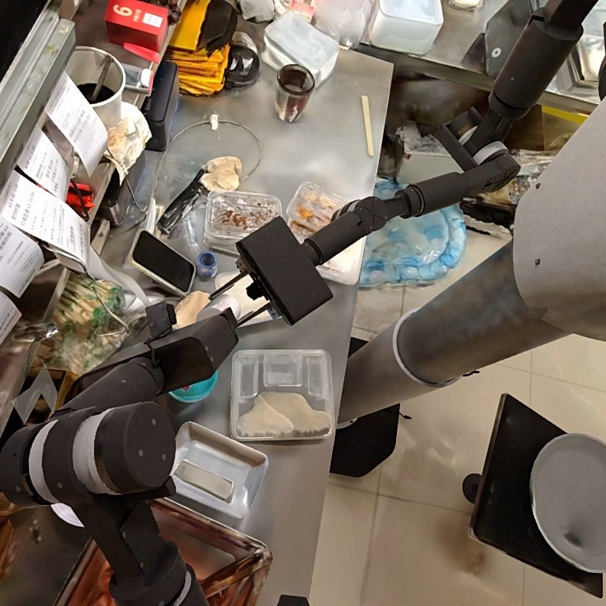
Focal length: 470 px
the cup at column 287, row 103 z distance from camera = 1.134 metres
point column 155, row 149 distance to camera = 1.086 metres
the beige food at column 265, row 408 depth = 0.929 metres
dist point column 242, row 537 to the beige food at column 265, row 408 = 0.250 metres
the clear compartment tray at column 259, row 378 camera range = 0.970 metres
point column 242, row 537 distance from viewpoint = 0.737 metres
